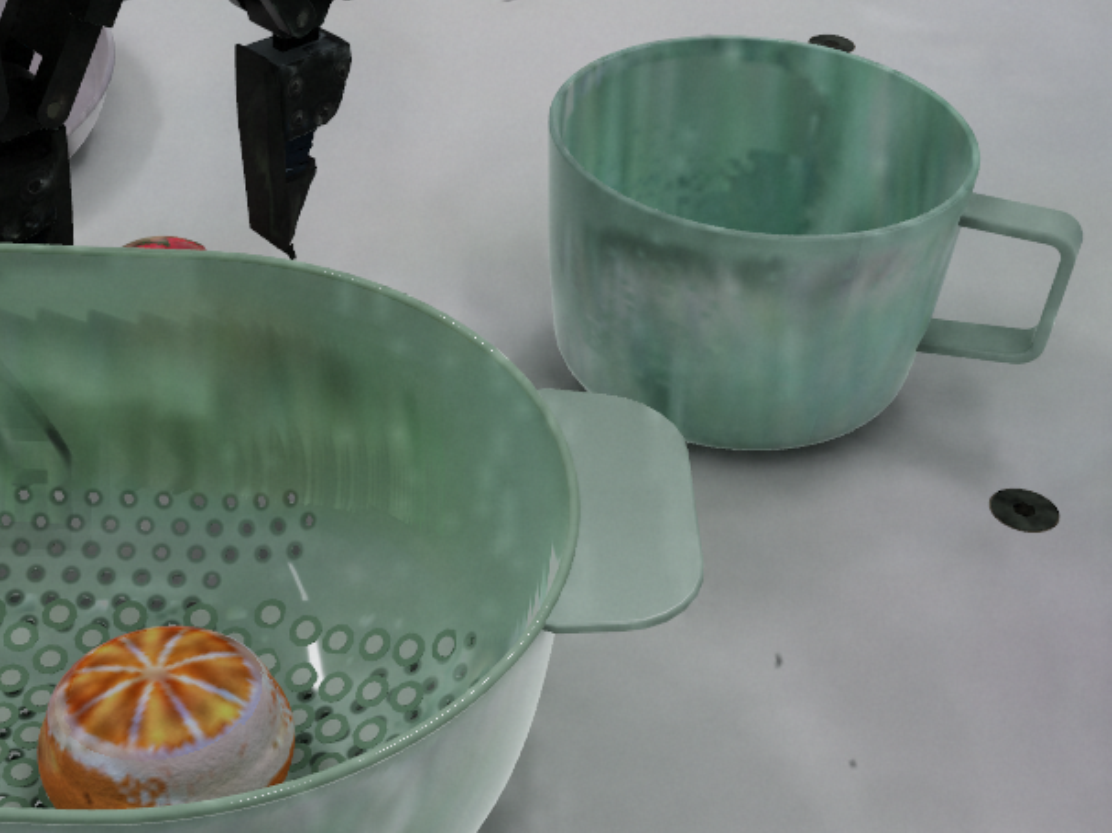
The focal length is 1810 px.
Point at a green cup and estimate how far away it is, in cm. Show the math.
Pixel: (799, 244)
Edge pixels: (547, 242), (1082, 242)
Span in the image = 1082 - 547 = 535 px
Physical span ≈ 14.9 cm
Depth = focal length * physical span / span in the image = 1810 * 14.9 / 535 = 50.4 cm
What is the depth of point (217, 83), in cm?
72.6
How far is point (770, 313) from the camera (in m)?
0.497
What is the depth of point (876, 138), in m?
0.575
